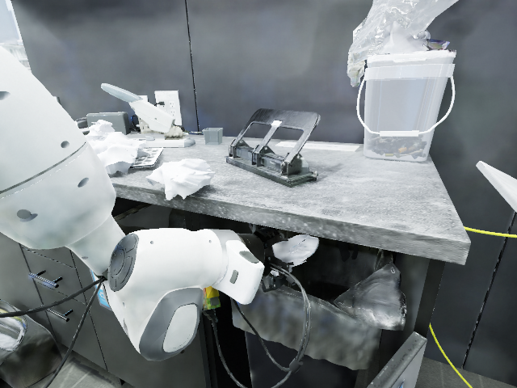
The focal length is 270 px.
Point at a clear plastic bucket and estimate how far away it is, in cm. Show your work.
Location: (414, 90)
Edges: (405, 62), (405, 160)
Apparent span = 160 - 62 = 98 px
Physical span ~ 23.3 cm
Depth = focal length * physical span / apparent span = 270 * 23.3 / 98 = 64.2 cm
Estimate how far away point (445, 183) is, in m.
0.88
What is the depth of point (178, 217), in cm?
111.6
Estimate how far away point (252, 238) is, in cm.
47.9
